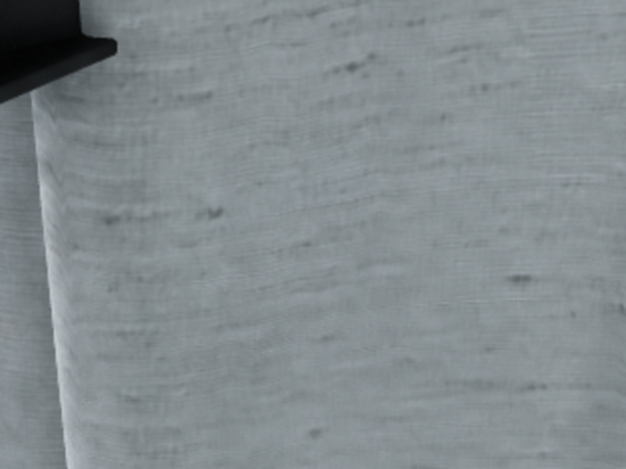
### Can you tell how far point 603,368 is from the camera in centimetres?
~35 cm

### Measure how far point 289,183 and point 154,48 are from each other. Measure in centimetres.
~4 cm

### Tell me how far it is between point 382,396 and point 617,150. Measure in centimetres.
~7 cm

### Given point 382,396 and point 259,86, return the one farther from the camera.
point 382,396

### what is distance of point 617,150 to the camera
Measure in centimetres.
~32 cm

### i need the depth for point 154,48
Measure in centimetres.
~29 cm

### what is distance of point 289,183 to the camera
Measure in centimetres.
~32 cm

### Taking 40 cm as the threshold, is point 165,171 beyond it from the camera? True or false?
false

